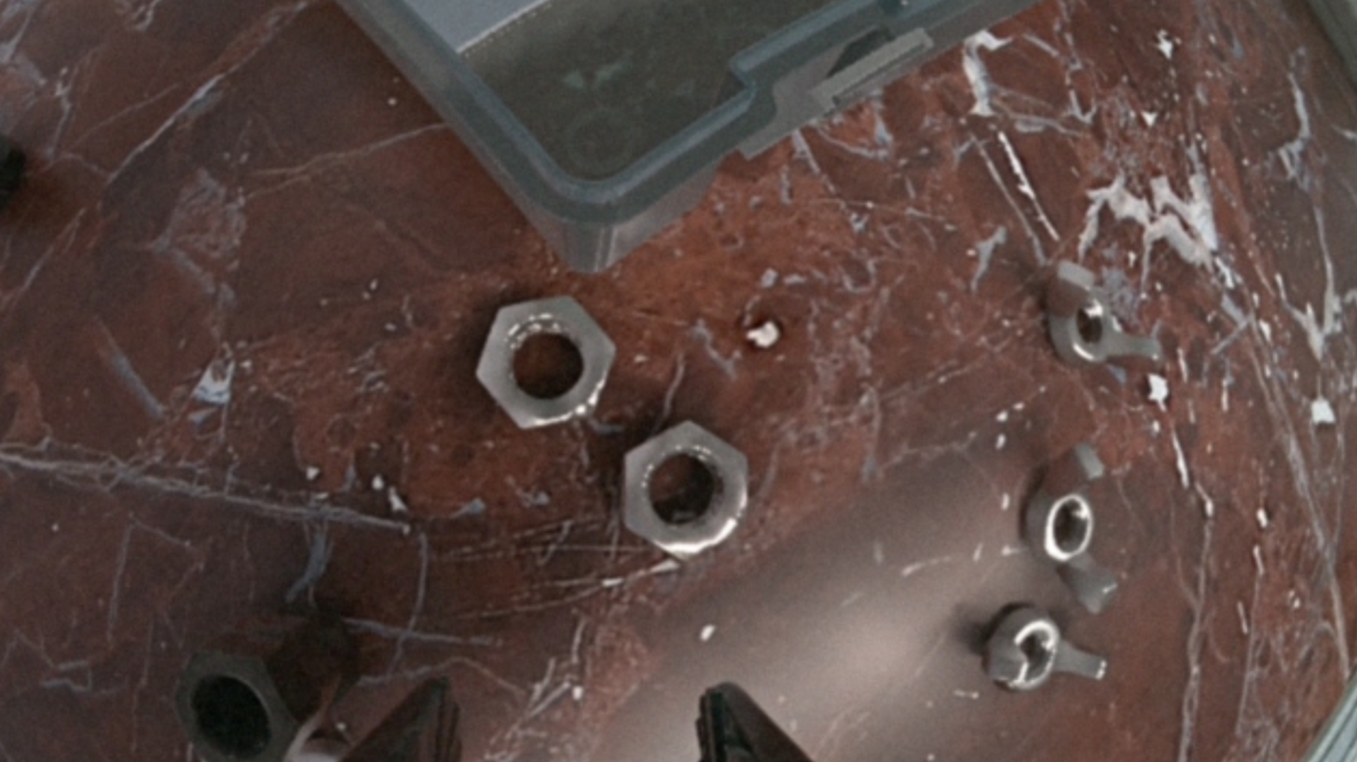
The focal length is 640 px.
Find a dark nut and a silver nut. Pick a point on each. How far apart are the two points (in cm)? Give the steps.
Dark nut: at (285, 676), depth ≈ 9.7 cm
Silver nut: at (697, 538), depth ≈ 12.0 cm
Offset in the image plane ≈ 7.5 cm
Depth offset = 12.0 - 9.7 = 2.3 cm
Total distance = sqrt(offset in the image plane^2 + depth offset^2) = sqrt(7.5^2 + 2.3^2) = 7.8 cm
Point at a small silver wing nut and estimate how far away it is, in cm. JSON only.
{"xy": [1079, 467], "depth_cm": 11.6}
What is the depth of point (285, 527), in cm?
13.1
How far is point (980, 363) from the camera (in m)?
0.13
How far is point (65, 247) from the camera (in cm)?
12.7
